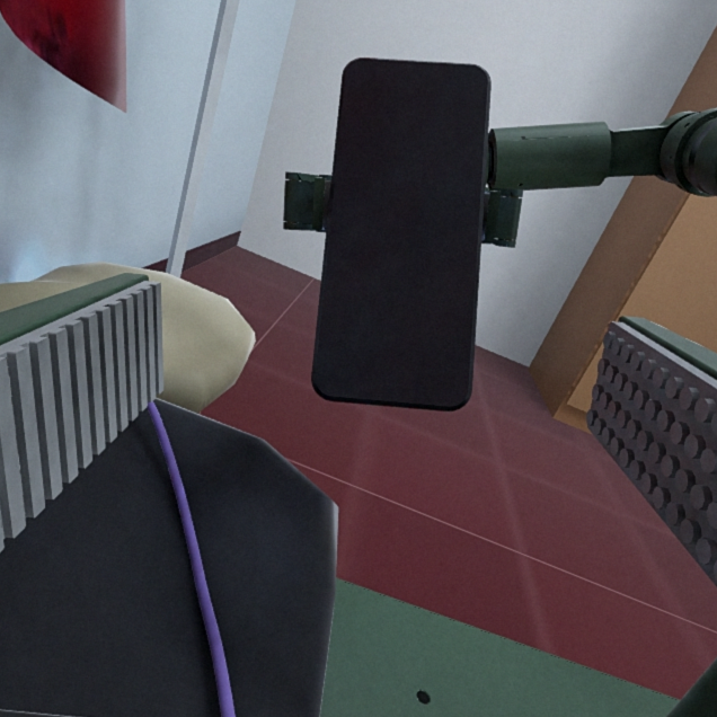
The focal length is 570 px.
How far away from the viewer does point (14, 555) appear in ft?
0.893

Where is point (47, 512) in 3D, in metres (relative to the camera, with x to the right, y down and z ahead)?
(-0.164, 0.081, 0.302)

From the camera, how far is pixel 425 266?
25.3 cm

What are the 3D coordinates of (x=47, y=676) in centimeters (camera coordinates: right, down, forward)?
(-12.5, 12.8, 23.0)

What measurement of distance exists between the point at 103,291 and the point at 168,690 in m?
0.219

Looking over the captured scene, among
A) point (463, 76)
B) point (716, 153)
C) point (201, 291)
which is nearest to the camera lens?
point (463, 76)

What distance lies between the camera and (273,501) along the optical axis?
1.265 feet

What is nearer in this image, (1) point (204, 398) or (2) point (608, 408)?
(2) point (608, 408)

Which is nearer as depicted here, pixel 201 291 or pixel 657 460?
pixel 657 460

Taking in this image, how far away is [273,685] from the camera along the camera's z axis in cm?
26.7

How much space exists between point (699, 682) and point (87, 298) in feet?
1.137

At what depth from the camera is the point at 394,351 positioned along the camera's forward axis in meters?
0.248

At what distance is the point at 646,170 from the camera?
22.65 inches

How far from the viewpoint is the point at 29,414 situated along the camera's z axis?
0.068 m

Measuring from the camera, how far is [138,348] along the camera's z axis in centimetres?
9.9

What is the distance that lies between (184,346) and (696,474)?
540 millimetres

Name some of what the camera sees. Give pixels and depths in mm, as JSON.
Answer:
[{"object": "purple wire hanger", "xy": [213, 640], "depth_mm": 263}, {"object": "phone", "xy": [407, 197], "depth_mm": 258}]

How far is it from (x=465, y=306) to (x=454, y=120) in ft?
0.286
